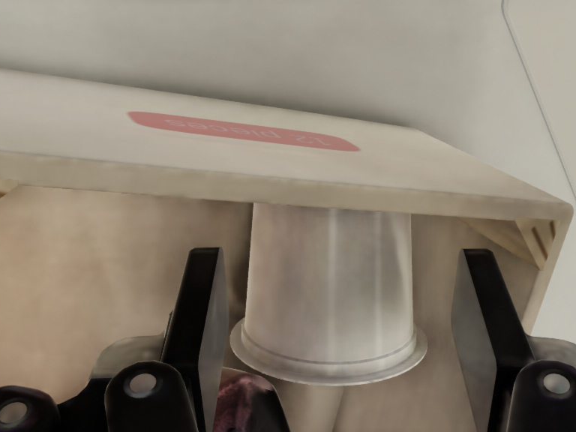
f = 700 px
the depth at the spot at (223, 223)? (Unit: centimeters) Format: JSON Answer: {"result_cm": 18.1}
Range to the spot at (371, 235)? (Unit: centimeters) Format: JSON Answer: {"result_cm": 15.3}
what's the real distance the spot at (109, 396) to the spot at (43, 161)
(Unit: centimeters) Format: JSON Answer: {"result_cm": 3.6}
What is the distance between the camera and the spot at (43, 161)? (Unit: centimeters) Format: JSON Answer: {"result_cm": 10.0}
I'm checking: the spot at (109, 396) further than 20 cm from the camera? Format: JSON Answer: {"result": false}
